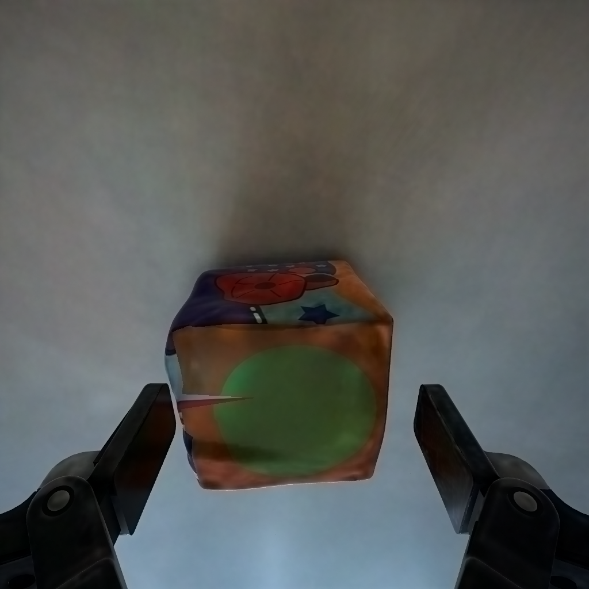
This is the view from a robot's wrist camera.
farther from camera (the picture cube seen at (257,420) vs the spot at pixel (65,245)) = spot at pixel (65,245)
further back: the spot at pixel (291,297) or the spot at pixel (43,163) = spot at pixel (43,163)
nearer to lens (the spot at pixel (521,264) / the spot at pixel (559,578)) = spot at pixel (559,578)
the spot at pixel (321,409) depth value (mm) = 126
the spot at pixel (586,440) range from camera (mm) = 239
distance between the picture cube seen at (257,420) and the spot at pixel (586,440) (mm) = 253
